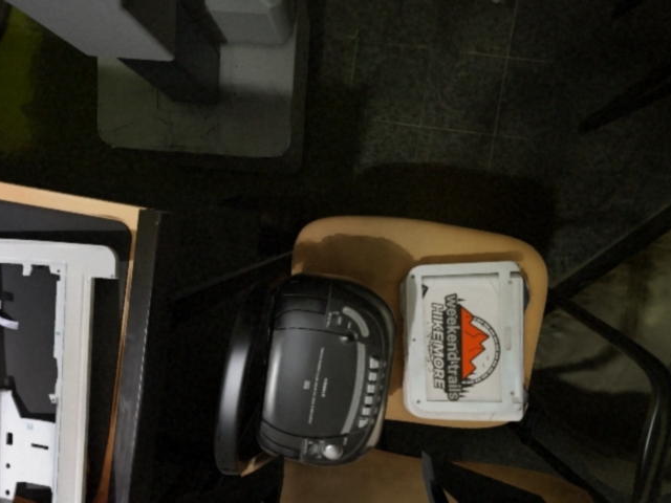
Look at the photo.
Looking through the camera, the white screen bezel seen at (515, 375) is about 17.8 inches away.
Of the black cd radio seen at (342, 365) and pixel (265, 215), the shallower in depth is the black cd radio seen at (342, 365).
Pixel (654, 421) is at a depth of 11.7 inches.
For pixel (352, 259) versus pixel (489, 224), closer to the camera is pixel (352, 259).
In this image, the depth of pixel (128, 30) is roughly 16.7 inches.
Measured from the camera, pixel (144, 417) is 9.9 inches away.
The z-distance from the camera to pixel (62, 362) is 9.1 inches.
